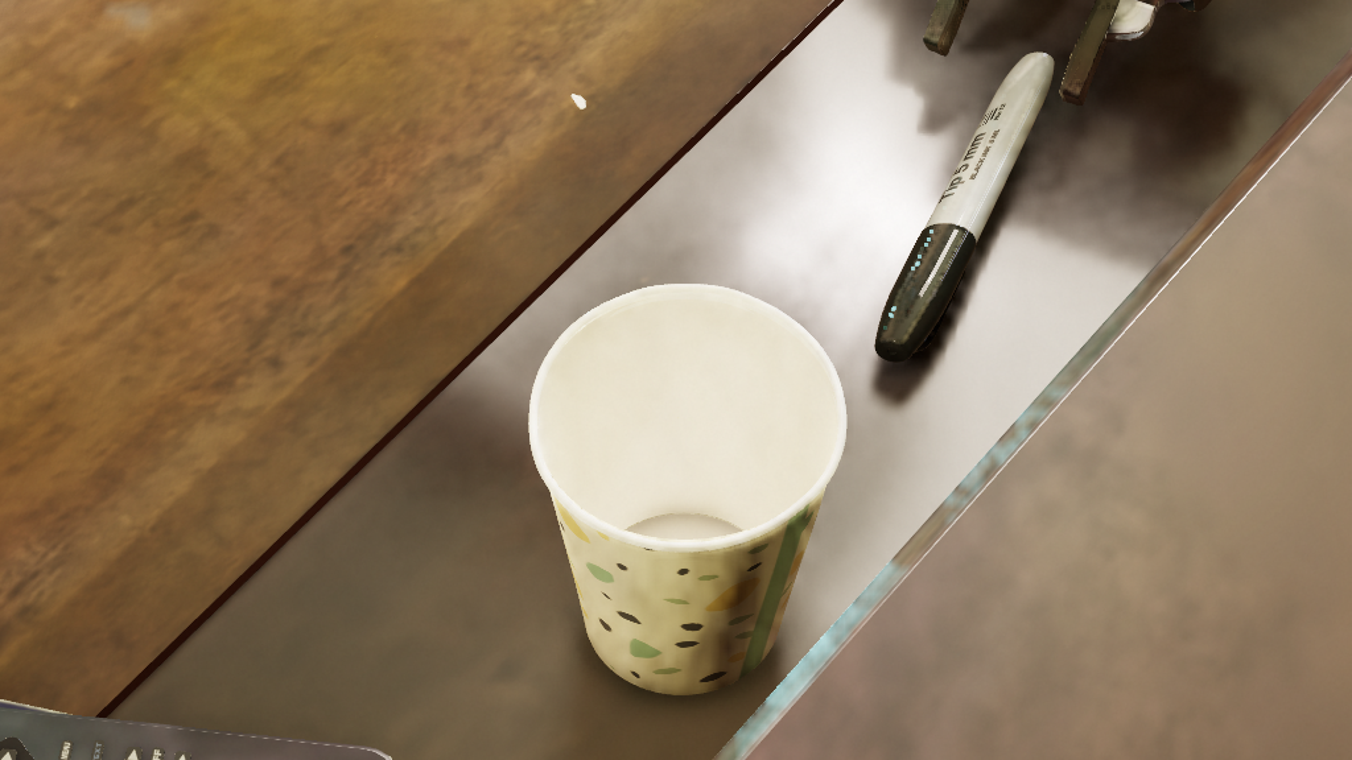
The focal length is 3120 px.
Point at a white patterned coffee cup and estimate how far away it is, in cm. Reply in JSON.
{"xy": [666, 446], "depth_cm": 93.7}
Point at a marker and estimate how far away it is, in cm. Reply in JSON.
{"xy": [979, 194], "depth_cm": 102.2}
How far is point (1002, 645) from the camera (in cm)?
65.4
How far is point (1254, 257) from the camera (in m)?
0.713
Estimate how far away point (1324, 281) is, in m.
0.709
